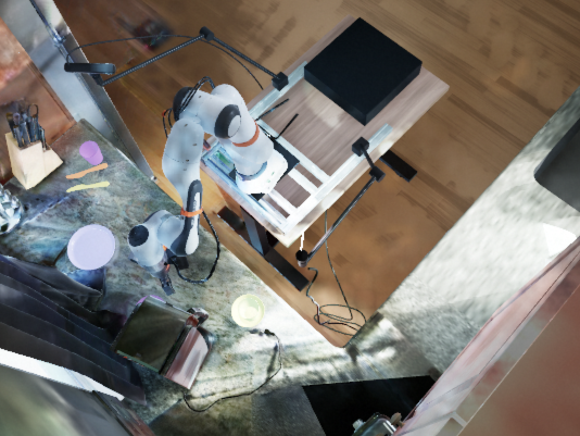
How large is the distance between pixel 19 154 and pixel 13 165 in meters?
0.14

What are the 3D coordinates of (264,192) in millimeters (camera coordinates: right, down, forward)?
(-104, -101, 2367)

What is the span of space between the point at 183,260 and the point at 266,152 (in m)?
0.47

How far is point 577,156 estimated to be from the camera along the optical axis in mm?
2520

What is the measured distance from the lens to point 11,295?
1446 millimetres

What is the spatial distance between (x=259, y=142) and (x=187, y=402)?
3.049ft

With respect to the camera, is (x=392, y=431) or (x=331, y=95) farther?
(x=331, y=95)

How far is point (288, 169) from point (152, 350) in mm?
997

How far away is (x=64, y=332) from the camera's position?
160.2 centimetres

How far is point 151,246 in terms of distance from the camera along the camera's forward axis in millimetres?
1795

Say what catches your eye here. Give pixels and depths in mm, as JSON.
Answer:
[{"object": "wooden knife block", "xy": [33, 162], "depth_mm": 2264}, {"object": "pale lavender plate", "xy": [101, 248], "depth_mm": 2235}, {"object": "coffee maker", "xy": [176, 351], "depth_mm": 1722}]

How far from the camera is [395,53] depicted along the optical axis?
2.53 meters

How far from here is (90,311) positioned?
207.9cm

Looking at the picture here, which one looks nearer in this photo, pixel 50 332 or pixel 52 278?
pixel 50 332

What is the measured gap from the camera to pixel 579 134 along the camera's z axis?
256.0 cm

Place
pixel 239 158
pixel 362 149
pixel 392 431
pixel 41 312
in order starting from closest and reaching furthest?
pixel 41 312, pixel 392 431, pixel 239 158, pixel 362 149

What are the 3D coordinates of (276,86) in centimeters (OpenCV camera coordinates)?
(-6.0, -56.9, 254.6)

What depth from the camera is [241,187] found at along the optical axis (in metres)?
2.37
